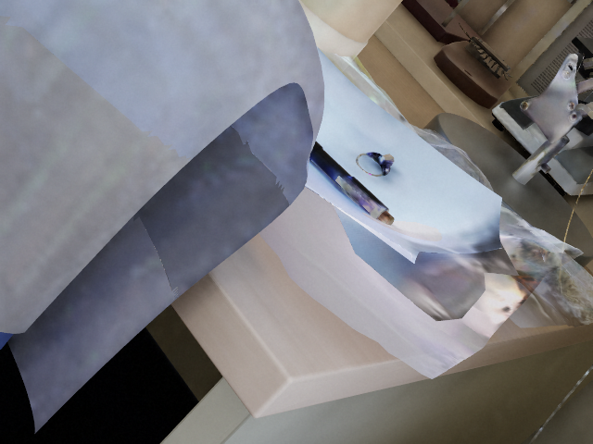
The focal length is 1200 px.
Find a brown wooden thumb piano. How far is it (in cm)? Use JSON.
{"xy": [485, 89], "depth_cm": 116.8}
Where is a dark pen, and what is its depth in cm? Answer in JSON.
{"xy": [345, 178], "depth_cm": 72.6}
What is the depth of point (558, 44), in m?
1.296
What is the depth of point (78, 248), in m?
0.537
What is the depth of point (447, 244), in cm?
72.5
